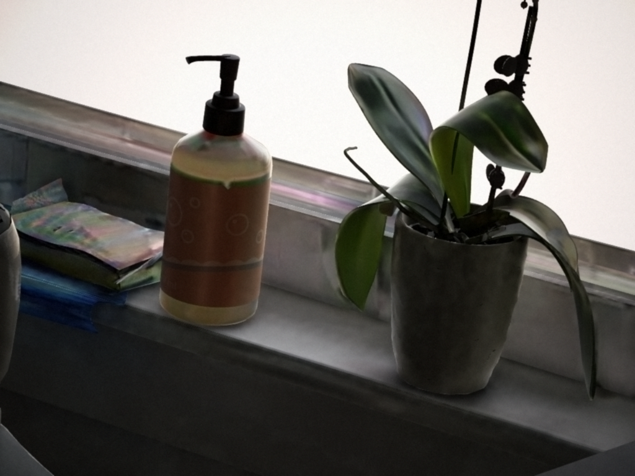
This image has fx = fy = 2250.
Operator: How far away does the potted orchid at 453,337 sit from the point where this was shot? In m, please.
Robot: Approx. 1.41 meters
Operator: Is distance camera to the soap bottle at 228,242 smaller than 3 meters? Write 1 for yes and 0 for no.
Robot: 1
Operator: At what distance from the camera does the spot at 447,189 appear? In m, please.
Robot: Approx. 1.40 meters
